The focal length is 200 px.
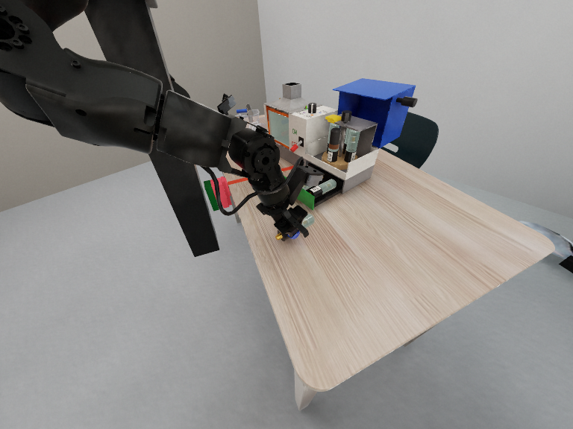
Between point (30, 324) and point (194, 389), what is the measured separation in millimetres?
1003

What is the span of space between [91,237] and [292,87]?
1.82 m

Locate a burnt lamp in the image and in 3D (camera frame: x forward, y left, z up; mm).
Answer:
(333, 132), at (518, -126, 217)

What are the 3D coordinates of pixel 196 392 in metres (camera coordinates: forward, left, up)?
(0.815, 0.375, -0.742)

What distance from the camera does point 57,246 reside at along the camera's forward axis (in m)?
1.42

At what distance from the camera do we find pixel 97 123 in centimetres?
17.1

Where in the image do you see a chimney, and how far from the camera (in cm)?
[292,99], 63.2 cm

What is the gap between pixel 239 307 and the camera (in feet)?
3.49

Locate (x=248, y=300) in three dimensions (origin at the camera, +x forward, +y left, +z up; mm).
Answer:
(1089, 214, -480)

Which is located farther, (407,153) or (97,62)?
(407,153)

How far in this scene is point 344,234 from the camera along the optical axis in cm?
45.8

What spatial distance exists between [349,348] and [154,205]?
1945 millimetres

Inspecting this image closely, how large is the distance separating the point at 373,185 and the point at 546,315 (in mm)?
1264

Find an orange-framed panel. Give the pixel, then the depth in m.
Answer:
(281, 122), 0.658 m

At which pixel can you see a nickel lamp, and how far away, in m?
(324,188), 0.539 m

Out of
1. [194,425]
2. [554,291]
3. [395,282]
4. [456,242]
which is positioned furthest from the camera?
[554,291]

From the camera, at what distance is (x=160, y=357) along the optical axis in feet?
2.98

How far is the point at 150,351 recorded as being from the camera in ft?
3.04

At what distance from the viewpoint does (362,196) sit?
0.56 metres

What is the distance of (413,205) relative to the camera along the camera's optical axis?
526 mm

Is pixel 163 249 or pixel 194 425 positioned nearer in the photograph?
pixel 194 425
